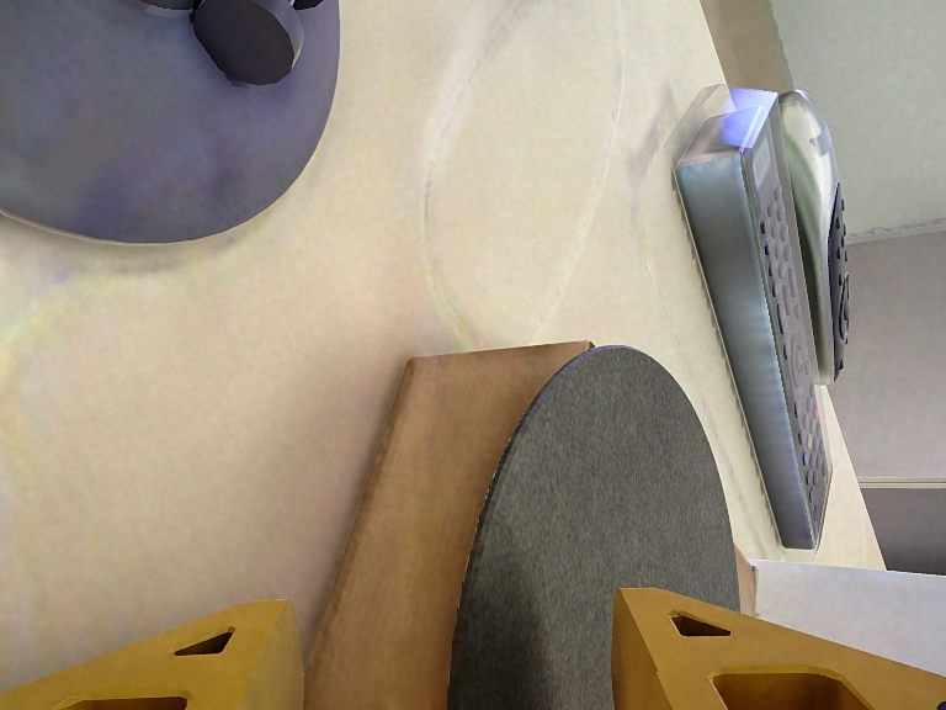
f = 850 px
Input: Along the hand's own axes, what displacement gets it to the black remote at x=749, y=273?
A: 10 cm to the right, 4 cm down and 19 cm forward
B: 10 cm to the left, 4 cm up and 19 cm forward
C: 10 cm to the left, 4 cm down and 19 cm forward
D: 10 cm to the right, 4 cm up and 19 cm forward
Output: A
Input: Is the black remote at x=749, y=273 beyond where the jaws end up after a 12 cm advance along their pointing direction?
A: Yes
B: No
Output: A
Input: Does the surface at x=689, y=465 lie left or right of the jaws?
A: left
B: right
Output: B
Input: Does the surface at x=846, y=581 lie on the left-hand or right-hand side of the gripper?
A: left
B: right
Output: B
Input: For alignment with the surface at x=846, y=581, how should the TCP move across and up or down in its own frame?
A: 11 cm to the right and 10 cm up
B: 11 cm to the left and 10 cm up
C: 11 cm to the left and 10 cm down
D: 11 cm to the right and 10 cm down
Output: D
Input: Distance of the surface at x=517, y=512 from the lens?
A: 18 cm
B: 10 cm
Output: B
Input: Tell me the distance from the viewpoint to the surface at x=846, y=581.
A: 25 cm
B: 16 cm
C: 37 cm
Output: A
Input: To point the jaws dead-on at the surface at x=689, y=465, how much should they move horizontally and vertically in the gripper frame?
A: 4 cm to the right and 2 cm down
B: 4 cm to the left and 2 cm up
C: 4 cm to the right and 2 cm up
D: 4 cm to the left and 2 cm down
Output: A
